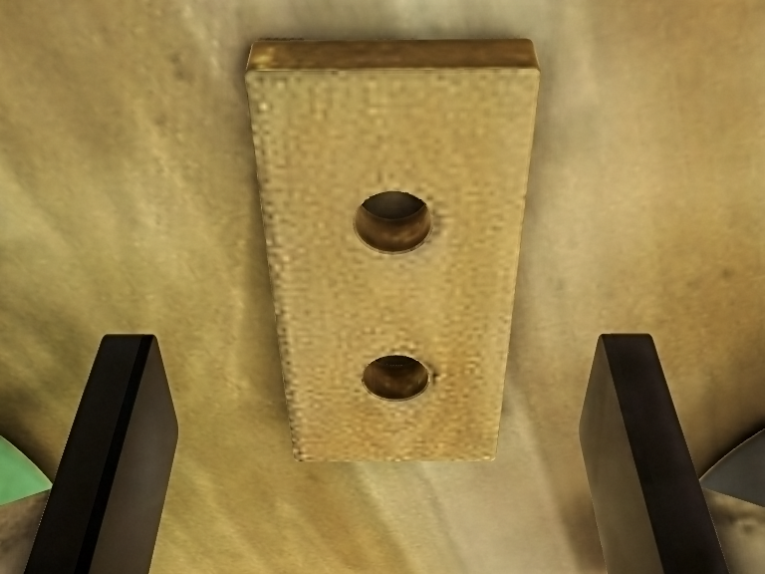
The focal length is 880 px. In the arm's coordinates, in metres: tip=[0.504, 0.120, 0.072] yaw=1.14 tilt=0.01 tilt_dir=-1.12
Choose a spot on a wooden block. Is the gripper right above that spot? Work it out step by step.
Wooden block: pixel (482, 135)
Going straight down, the gripper lands at: (379, 258)
Offset right in the image ≈ 0.016 m
Offset up in the image ≈ 0.024 m
Image right, in the arm's axes = (cos(yaw), sin(yaw)) = (cos(1.14), sin(1.14)) = (0.418, 0.909)
Image up, in the arm's axes = (-sin(yaw), cos(yaw)) = (-0.909, 0.418)
Move = offset right × image right + offset up × image up = 0.016 × (0.418, 0.909) + 0.024 × (-0.909, 0.418) = (-0.015, 0.025) m
Target = tip + move = (0.504, 0.120) + (-0.015, 0.025) = (0.489, 0.145) m
Length of the move = √((-0.015)² + 0.025²) = 0.029 m
Lined up (within 0.02 m)? 0.029 ≥ 0.02, so no
